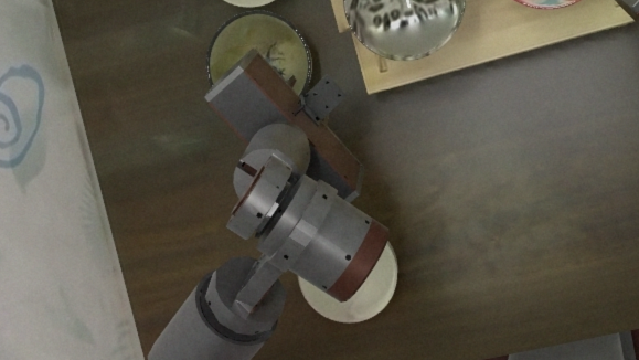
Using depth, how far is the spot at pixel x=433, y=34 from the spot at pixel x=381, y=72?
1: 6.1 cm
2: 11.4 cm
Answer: 2
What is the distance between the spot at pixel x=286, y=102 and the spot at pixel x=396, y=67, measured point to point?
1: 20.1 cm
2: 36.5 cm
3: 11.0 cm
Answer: 1
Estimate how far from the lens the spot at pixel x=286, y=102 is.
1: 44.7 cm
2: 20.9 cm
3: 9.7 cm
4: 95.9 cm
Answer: 4
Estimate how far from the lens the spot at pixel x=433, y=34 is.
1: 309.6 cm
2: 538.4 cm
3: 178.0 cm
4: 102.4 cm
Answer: 4
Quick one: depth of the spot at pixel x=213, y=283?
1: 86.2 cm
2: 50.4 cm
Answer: 1
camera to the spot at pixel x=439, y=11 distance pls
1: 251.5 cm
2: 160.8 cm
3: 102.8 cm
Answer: 3
